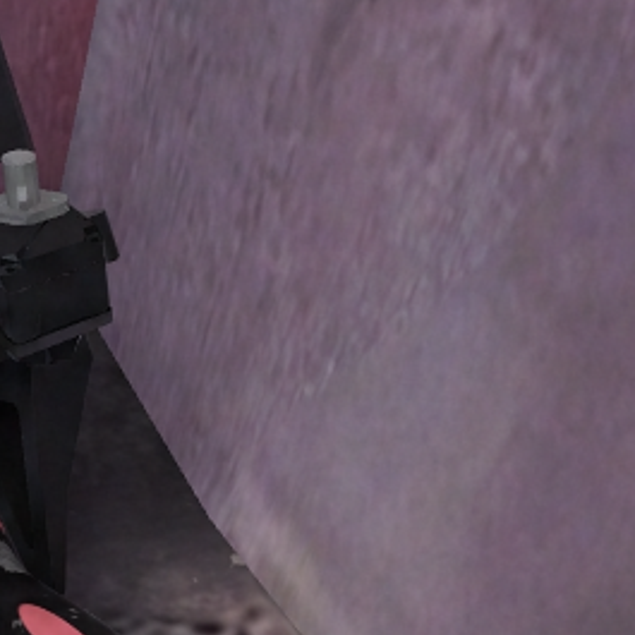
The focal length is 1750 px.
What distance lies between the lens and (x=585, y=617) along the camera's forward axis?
0.487 metres

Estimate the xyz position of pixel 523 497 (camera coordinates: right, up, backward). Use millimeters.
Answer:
(60, -52, -506)

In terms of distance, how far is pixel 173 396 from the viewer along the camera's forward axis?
655mm

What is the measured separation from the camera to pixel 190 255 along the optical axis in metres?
0.640

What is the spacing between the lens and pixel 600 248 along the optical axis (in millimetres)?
471

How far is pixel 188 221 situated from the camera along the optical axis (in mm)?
640

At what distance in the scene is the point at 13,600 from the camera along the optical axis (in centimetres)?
47.9

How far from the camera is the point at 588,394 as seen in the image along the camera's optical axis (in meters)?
0.481

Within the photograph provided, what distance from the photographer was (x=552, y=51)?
18.78 inches

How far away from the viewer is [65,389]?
465 millimetres
